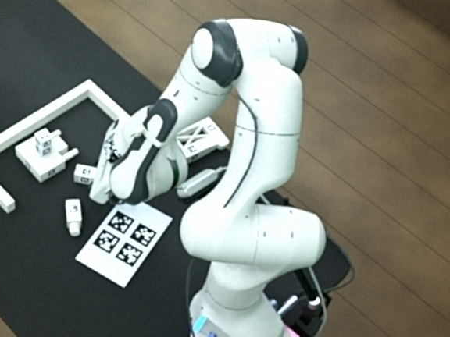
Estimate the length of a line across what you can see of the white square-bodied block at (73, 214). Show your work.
Physical span ≈ 8.5 cm
Opposite edges: (73, 199), (73, 235)
Apparent span = 235 − 199 = 36 px
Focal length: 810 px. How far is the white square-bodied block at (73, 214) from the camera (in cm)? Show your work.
Distance from the camera = focal length × physical span ÷ apparent span = 810 × 8.5 ÷ 36 = 191.2 cm
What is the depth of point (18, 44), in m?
2.15
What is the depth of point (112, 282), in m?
1.77
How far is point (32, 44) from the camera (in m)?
2.16
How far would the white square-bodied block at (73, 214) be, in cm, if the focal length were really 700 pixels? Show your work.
Distance from the camera = focal length × physical span ÷ apparent span = 700 × 8.5 ÷ 36 = 165.3 cm
